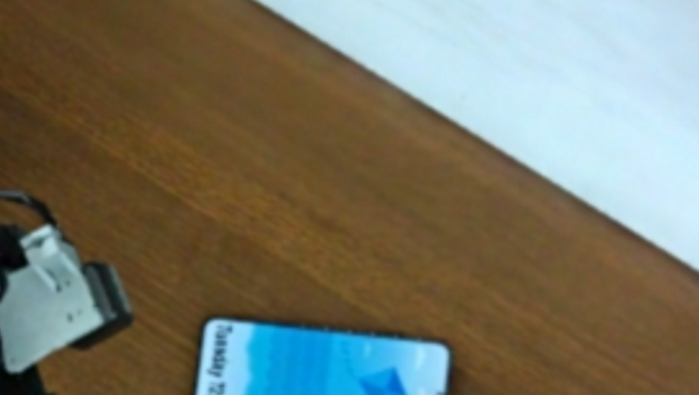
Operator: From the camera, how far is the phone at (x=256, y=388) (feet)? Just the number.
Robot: 12.3
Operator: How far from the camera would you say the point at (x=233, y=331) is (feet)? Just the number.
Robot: 12.4
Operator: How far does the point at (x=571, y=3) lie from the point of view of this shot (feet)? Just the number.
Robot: 12.0
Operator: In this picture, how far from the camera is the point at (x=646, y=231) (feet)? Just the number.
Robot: 12.5
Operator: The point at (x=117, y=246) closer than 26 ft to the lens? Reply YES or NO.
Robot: YES
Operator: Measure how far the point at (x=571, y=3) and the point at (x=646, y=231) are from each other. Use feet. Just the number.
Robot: 0.7
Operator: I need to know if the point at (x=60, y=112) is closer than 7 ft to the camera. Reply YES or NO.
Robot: NO
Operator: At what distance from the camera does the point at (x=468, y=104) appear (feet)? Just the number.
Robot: 12.6
